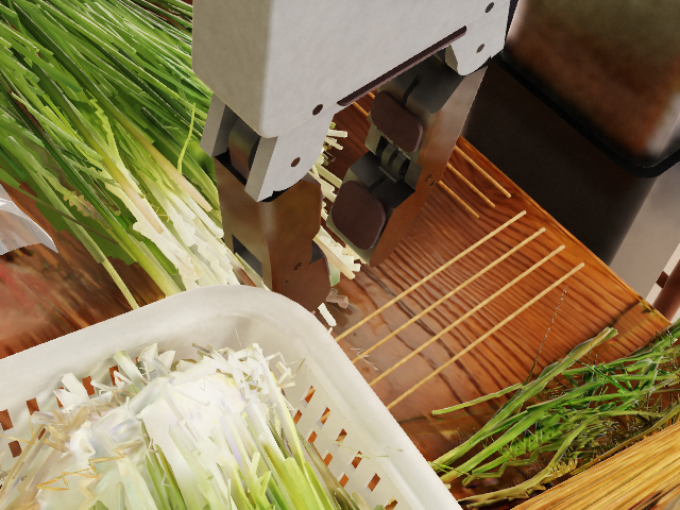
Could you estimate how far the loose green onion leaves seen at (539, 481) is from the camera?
565 mm
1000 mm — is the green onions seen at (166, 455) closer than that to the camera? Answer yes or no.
Yes
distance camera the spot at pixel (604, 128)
681 mm
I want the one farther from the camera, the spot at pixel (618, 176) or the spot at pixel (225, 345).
The spot at pixel (618, 176)
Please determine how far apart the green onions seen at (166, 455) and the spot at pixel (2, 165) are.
290 mm
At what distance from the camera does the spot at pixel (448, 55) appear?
487 mm
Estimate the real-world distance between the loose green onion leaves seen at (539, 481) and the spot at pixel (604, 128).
230 mm
